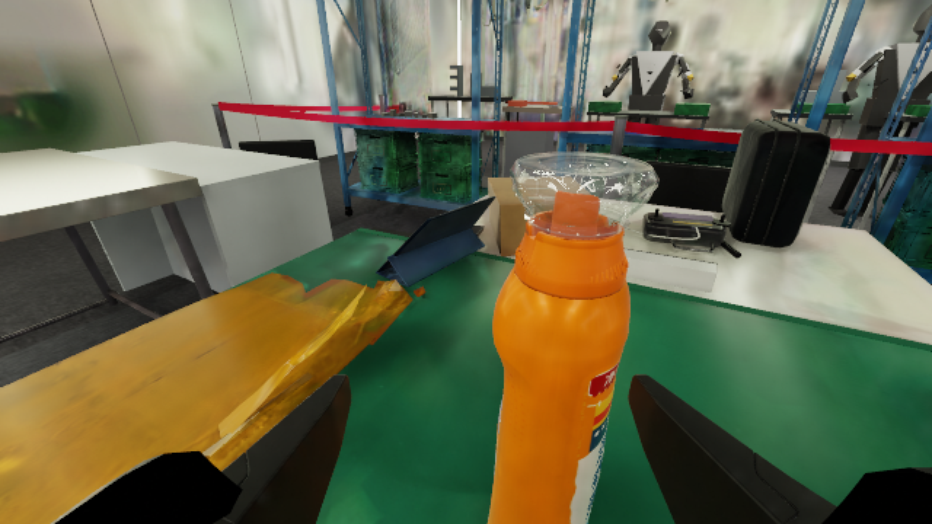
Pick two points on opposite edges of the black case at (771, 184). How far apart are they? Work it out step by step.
Real size ≈ 27.1 cm
Endpoints: (751, 244), (792, 122)
Size in the image = √((792 − 751)² + (244 − 122)²) = 129 px
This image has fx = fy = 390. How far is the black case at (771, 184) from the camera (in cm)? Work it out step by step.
Depth = focal length × real size / size in the image = 390 × 27.1 / 129 = 81.9 cm
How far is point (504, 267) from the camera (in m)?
0.764
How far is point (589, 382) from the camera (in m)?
0.184
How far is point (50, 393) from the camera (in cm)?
45.7
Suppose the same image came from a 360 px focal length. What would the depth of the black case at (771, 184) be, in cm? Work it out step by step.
Depth = focal length × real size / size in the image = 360 × 27.1 / 129 = 75.6 cm
